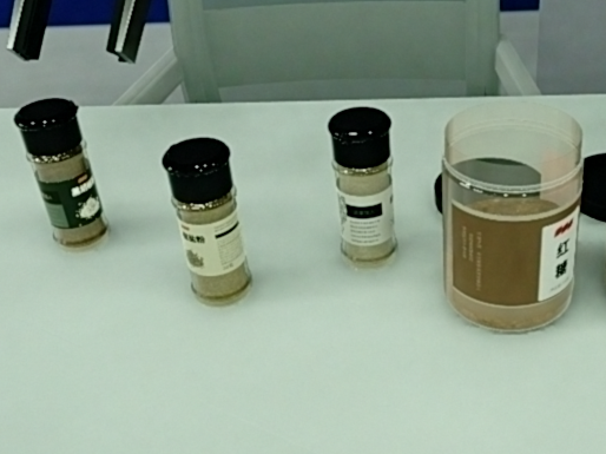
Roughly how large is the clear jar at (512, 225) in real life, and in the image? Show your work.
Actual size ≈ 14.1 cm
Edge pixels: (512, 101), (512, 331)
Size in the image = 331 - 101 = 230 px
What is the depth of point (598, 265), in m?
0.55
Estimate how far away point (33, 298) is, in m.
0.55
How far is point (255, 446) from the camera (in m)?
0.43
